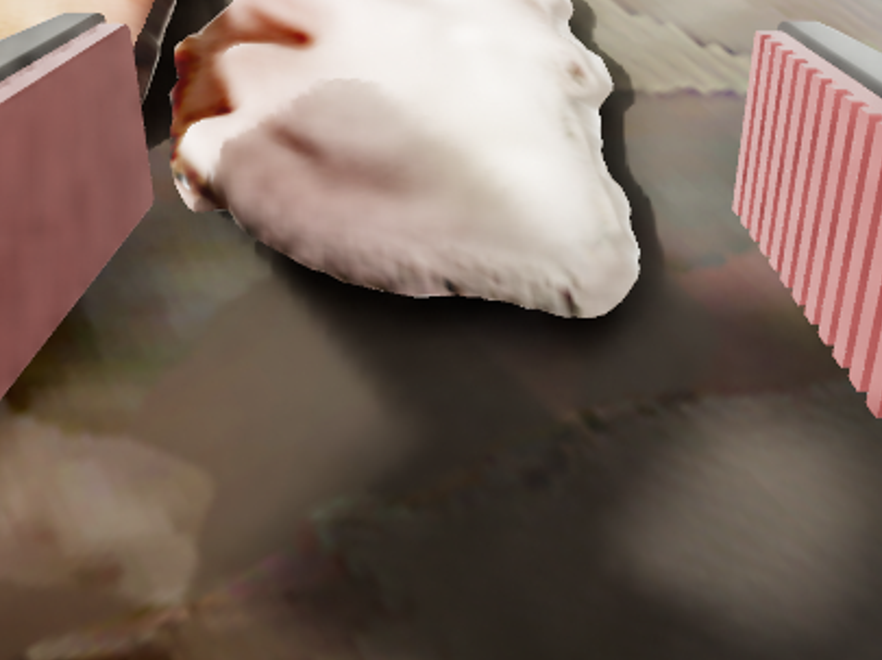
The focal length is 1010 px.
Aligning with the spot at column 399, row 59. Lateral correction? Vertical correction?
7 mm left / 0 mm up.
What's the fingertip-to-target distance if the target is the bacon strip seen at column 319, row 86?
Approximately 26 mm.
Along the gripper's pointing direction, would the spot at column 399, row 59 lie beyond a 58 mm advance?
No.
